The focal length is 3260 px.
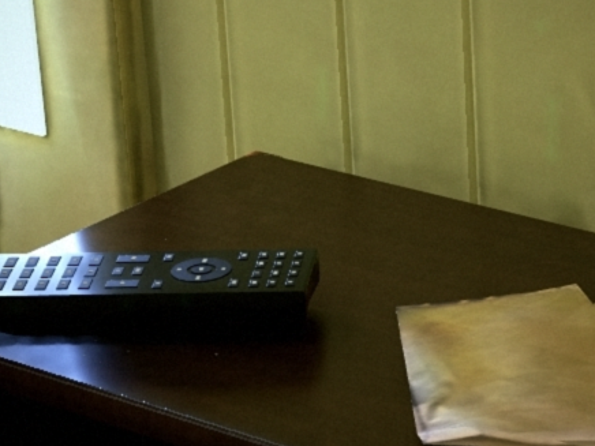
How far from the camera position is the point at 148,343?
1435mm

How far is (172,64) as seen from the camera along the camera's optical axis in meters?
1.736

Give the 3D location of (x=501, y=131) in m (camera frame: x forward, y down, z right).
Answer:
(1.595, -0.045, 0.100)

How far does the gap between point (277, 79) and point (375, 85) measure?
6.8cm

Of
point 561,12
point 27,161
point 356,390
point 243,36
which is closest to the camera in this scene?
point 356,390

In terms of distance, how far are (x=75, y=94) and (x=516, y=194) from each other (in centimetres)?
28.6

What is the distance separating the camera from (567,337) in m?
1.399

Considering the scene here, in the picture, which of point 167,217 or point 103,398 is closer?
point 103,398

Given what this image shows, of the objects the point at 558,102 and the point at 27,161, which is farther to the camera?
the point at 27,161

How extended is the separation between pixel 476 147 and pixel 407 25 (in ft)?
0.230

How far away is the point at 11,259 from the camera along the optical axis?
147.0 centimetres

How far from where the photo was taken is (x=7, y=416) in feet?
5.015

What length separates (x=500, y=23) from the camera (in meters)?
1.573

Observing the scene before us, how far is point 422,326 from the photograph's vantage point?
1.426m

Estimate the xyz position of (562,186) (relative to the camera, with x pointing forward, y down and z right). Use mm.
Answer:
(1579, -18, 129)

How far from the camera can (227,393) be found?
4.524ft

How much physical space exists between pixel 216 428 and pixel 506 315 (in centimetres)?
15.5
